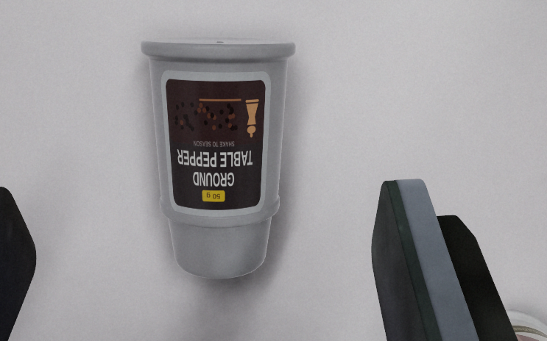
[INFO] dist the surface at x=59, y=61 to the surface at x=417, y=151: 12.4 cm
[INFO] dist the pepper shaker at x=219, y=82 to the surface at x=260, y=293: 8.5 cm
[INFO] dist the surface at x=447, y=154 to the surface at x=105, y=156: 11.6 cm
[INFO] dist the surface at x=339, y=238 to the surface at x=315, y=123: 4.1 cm
[INFO] depth to the pepper shaker at x=219, y=82: 14.4 cm
